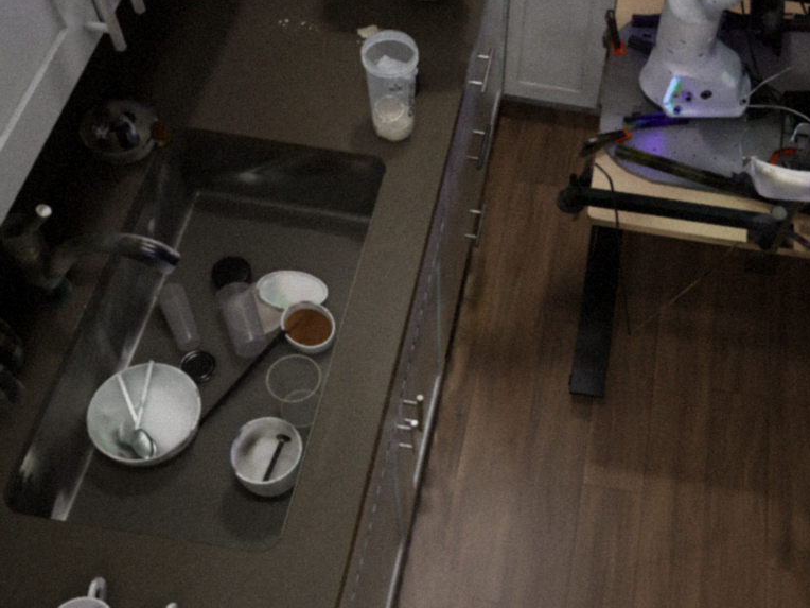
For a two-finger grasp, how wide is the small round bowl at column 317, row 334? 0.09 meters
Distance of the small round bowl at column 317, row 334 from the lens? 1.80 meters
To pick up the clear blender bottle at column 394, row 77, how wide is it across? 0.08 meters
Whats the length of the clear blender bottle at column 394, row 77 0.19 meters
How far from the small round bowl at column 317, row 334 is the clear blender bottle at column 394, row 77? 0.46 meters
